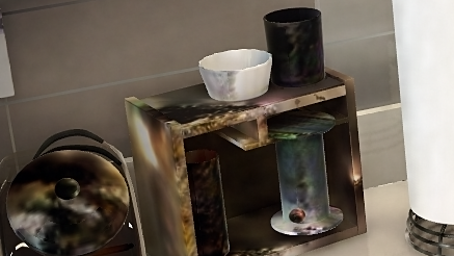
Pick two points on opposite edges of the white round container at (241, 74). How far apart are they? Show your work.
Physical span ~ 7.8 cm
Endpoints: (202, 78), (269, 72)
Span in pixels = sqrt((269 - 202)**2 + (78 - 72)**2) = 67 px
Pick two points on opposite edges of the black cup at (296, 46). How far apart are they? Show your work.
Physical span ~ 6.5 cm
Endpoints: (268, 50), (323, 44)
Span in pixels = sqrt((323 - 268)**2 + (50 - 44)**2) = 55 px
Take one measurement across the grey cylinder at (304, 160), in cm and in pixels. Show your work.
Physical span ~ 14.7 cm
Endpoints: (302, 111), (307, 234)
Span in pixels = sqrt((307 - 302)**2 + (234 - 111)**2) = 123 px
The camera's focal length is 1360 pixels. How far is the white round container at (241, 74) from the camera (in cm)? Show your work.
Depth = focal length * physical span / span in pixels = 1360 * 7.8 / 67 = 158.3 cm
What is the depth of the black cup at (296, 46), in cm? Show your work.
Depth = focal length * physical span / span in pixels = 1360 * 6.5 / 55 = 160.7 cm
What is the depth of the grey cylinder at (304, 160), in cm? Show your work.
Depth = focal length * physical span / span in pixels = 1360 * 14.7 / 123 = 162.5 cm
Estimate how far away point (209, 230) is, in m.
1.579
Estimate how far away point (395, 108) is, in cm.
177.9
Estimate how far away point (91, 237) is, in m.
1.479
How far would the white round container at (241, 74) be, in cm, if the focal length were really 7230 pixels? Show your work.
Depth = focal length * physical span / span in pixels = 7230 * 7.8 / 67 = 841.7 cm
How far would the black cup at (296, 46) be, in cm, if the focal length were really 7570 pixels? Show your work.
Depth = focal length * physical span / span in pixels = 7570 * 6.5 / 55 = 894.6 cm
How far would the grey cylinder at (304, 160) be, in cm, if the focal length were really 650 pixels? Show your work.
Depth = focal length * physical span / span in pixels = 650 * 14.7 / 123 = 77.7 cm
